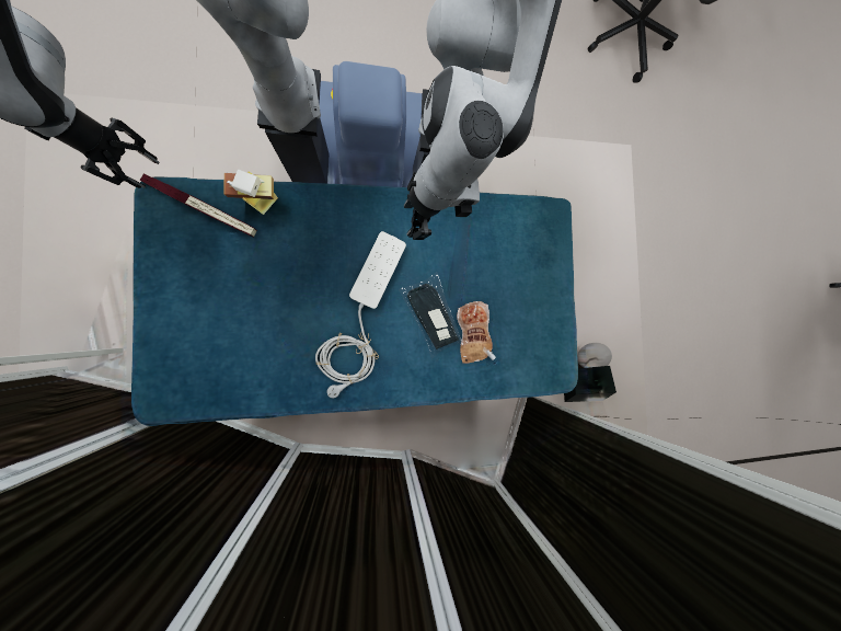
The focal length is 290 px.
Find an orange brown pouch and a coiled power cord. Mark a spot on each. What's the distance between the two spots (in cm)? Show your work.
Orange brown pouch: pixel (476, 343), depth ≈ 95.0 cm
Coiled power cord: pixel (335, 391), depth ≈ 87.0 cm
Difference in the image plane ≈ 46.4 cm
Depth difference = 95.0 - 87.0 = 8.0 cm
Total distance = sqrt(difference in the image plane^2 + depth difference^2) = sqrt(46.4^2 + 8.0^2) = 47.1 cm
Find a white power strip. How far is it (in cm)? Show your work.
Location: (367, 287)
Edges: (359, 308), (394, 236)
Apparent size = sqrt((394 - 359)^2 + (308 - 236)^2) = 80 px
Real size ≈ 25.3 cm
Distance = focal length * real size / apparent size = 290 * 25.3 / 80 = 91.7 cm
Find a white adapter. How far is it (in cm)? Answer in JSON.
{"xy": [244, 183], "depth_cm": 76.0}
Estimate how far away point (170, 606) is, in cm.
60.3
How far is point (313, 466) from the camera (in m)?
1.30
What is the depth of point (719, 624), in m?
0.64
